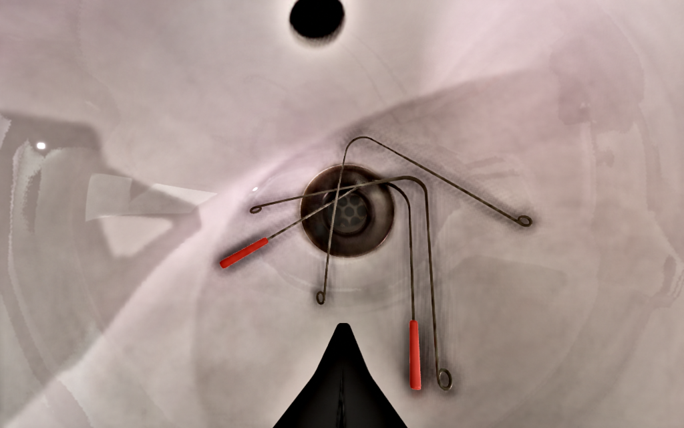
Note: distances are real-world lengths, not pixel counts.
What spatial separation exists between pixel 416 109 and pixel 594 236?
0.122 meters

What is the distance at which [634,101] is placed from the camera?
106 mm

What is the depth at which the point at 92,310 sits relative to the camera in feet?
0.337

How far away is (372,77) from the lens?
13.9cm

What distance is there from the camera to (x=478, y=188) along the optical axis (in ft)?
0.554

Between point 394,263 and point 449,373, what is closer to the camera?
point 449,373

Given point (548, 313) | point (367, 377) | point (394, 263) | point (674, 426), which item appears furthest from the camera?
point (394, 263)

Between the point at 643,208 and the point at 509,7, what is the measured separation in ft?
0.366

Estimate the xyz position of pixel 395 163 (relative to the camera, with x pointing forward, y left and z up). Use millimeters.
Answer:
(190, -43, 41)

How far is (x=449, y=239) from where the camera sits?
0.177 m

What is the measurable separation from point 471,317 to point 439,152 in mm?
115

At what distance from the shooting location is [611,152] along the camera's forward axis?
0.116 m

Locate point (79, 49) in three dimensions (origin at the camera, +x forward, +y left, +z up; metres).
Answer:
(0.084, 0.093, 0.058)

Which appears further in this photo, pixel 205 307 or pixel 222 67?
pixel 205 307

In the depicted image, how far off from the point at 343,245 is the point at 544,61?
0.520 feet

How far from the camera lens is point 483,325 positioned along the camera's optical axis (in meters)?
0.138

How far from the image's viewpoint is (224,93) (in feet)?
0.395

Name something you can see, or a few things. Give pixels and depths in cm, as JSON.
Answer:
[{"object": "red tipped bent wire", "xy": [415, 350], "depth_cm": 12.9}, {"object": "bent metal wire", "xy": [429, 170], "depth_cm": 16.1}]
